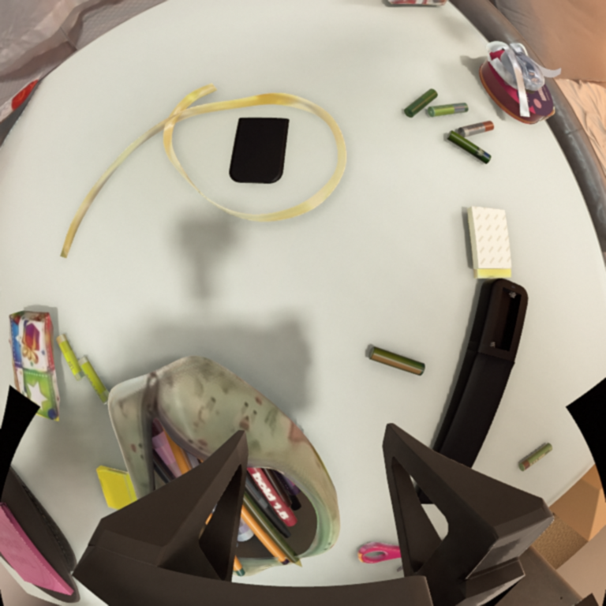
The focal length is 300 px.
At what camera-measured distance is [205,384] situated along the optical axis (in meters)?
0.17

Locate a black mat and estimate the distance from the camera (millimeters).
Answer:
[15, 475], 200 millimeters

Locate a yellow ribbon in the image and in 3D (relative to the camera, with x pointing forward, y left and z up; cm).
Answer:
(259,99), at (20.5, 3.6, 17.0)

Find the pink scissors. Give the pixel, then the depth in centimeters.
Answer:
(392, 551), 20.4 centimeters

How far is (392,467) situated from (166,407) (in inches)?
4.96

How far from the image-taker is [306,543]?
19.6cm

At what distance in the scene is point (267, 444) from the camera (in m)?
0.17

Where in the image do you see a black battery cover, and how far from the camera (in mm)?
[262,140], 207 mm

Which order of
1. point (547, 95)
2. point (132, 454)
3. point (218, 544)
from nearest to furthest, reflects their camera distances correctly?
point (218, 544) → point (132, 454) → point (547, 95)

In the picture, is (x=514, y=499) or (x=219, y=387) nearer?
(x=514, y=499)

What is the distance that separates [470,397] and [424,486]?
15.8 cm

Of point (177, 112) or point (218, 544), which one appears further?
point (177, 112)

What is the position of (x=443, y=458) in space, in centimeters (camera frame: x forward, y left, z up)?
(7.5, -4.3, -4.8)

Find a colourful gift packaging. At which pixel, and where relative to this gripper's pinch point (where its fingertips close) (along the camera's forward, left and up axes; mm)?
(33, 381), offset (64, 246, -12)

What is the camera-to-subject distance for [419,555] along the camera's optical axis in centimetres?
7.1

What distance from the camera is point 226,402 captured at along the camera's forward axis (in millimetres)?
170

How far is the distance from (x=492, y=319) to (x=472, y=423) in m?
0.09

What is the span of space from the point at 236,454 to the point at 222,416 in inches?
2.93

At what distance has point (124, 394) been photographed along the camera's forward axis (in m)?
0.15

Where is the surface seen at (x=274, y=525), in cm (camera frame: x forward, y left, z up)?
(17.9, 2.1, -16.8)

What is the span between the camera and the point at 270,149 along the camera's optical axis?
8.16 inches

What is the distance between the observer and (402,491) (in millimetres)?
92
